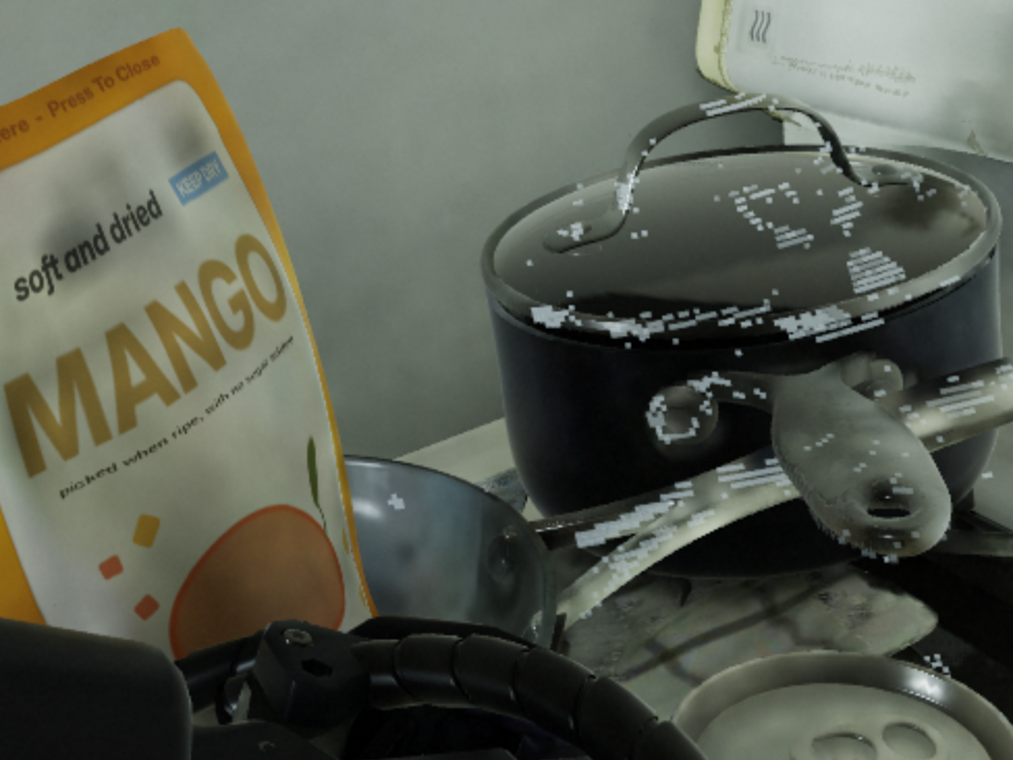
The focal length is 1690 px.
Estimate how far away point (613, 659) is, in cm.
48.9
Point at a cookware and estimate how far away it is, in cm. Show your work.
Location: (563, 260)
Opposite edges: (479, 258), (985, 186)
Apparent size = √((985 − 479)² + (258 − 186)²) = 511 px
True size ≈ 16.8 cm
Depth = focal length × true size ÷ apparent size = 1690 × 16.8 ÷ 511 = 55.6 cm
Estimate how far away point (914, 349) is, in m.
0.487
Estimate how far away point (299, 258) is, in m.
0.671
